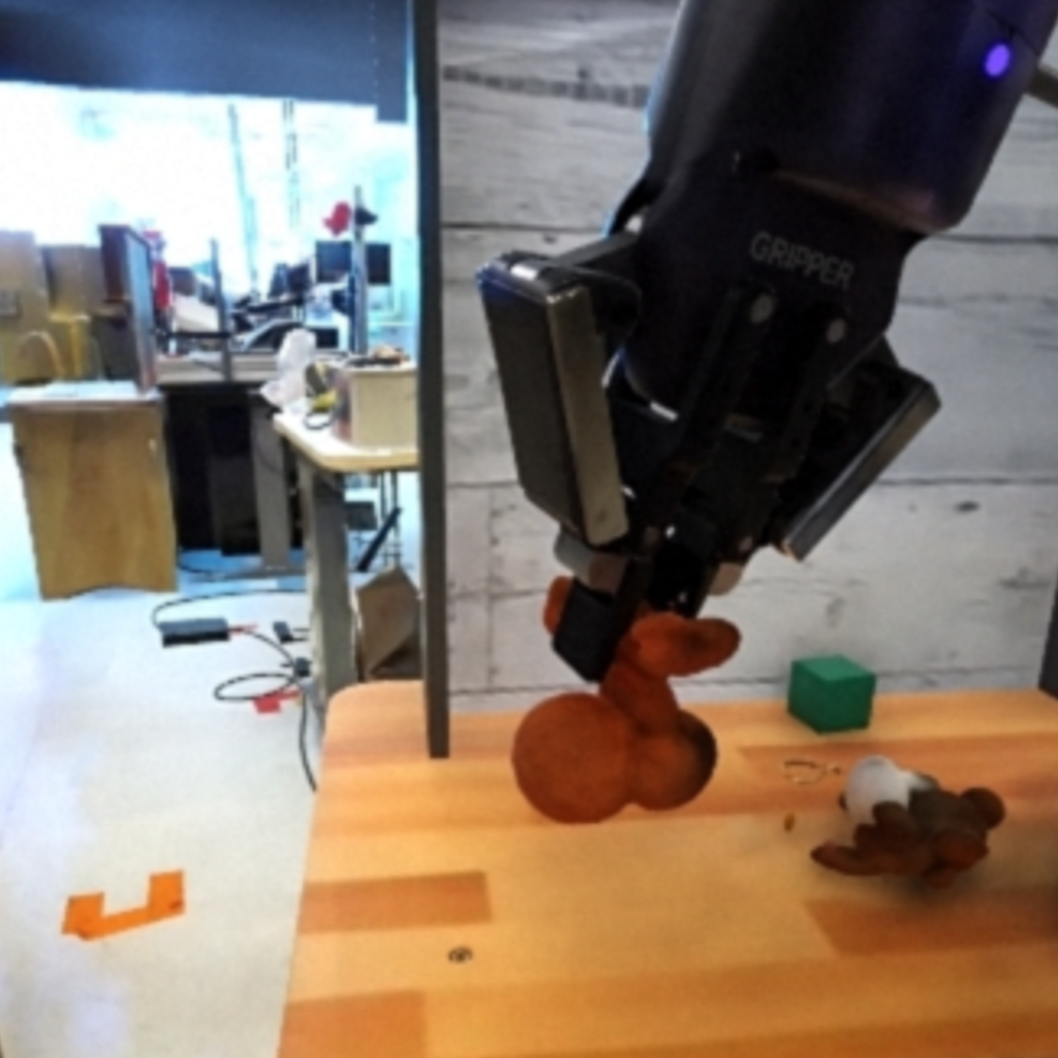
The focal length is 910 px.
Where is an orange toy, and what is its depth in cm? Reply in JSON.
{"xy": [581, 730], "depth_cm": 22.7}
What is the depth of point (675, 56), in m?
0.190
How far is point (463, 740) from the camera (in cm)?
44.2
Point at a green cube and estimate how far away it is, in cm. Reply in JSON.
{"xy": [818, 701], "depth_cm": 44.5}
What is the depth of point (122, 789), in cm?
157.0
